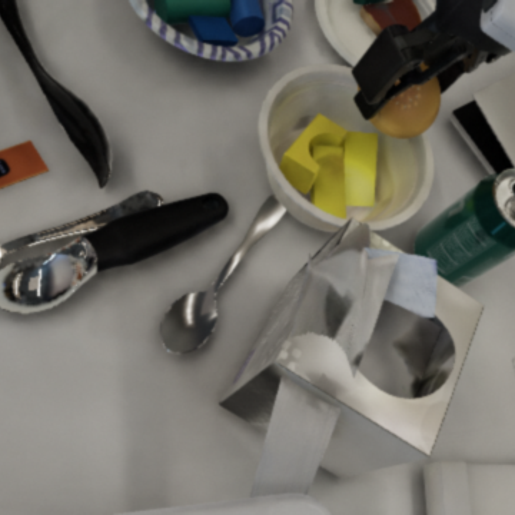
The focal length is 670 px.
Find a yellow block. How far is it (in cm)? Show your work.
Location: (362, 166)
Edges: (355, 205), (360, 131)
Size in pixels = sqrt((360 - 355)^2 + (205 - 131)^2) = 74 px
Physical size ≈ 6.4 cm
Depth = focal length * physical size / size in pixels = 670 * 6.4 / 74 = 57.9 cm
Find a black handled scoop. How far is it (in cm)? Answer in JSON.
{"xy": [29, 286], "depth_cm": 46.1}
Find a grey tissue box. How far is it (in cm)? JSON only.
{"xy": [381, 339], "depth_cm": 46.7}
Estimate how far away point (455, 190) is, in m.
0.654
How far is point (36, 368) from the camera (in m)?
0.449
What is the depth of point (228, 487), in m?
0.467
